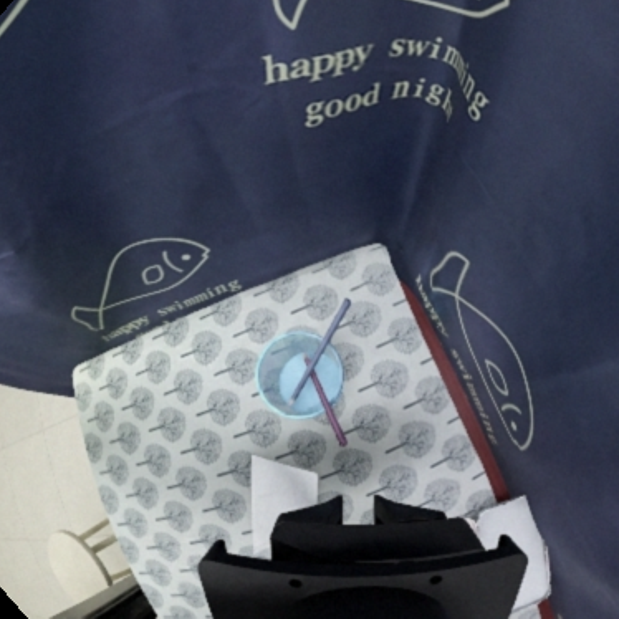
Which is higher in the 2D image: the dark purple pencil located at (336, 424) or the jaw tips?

the dark purple pencil located at (336, 424)

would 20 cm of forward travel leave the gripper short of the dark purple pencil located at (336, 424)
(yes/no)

no

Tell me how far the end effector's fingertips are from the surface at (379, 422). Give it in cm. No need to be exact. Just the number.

22

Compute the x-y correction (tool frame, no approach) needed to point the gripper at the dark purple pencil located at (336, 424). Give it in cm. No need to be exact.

left: 2 and up: 3

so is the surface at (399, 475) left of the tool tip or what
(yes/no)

no

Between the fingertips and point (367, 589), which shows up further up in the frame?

the fingertips

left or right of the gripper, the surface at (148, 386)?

left

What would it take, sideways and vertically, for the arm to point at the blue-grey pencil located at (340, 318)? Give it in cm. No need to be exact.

left: 1 and up: 12

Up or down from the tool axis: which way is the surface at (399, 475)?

down

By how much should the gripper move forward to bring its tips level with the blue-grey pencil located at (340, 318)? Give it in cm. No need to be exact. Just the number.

11

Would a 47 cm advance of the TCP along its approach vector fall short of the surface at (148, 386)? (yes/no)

no

